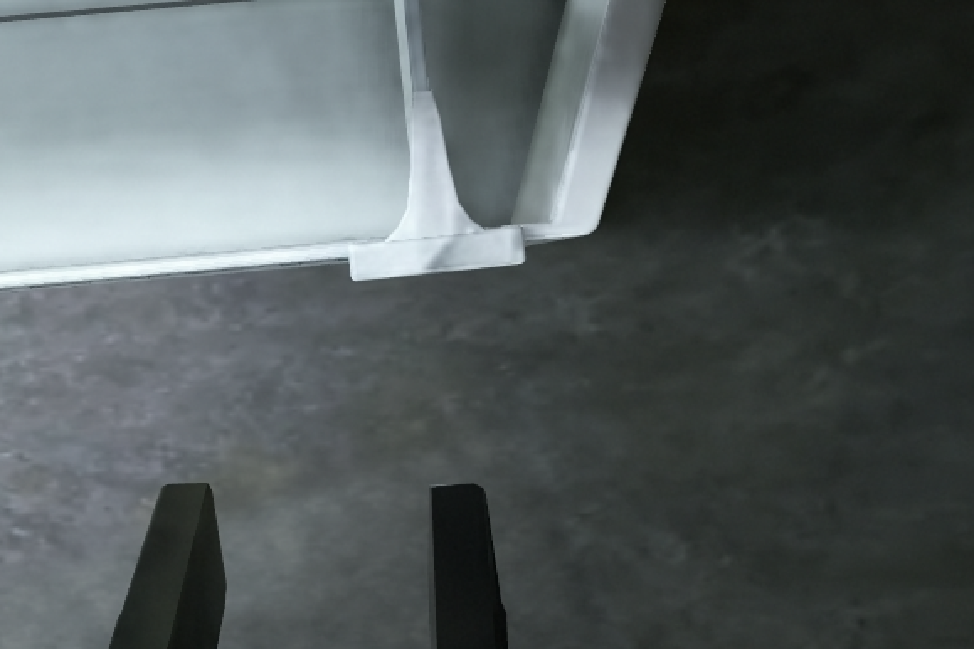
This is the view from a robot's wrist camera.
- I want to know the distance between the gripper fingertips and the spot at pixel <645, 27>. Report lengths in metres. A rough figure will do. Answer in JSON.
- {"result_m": 0.12}
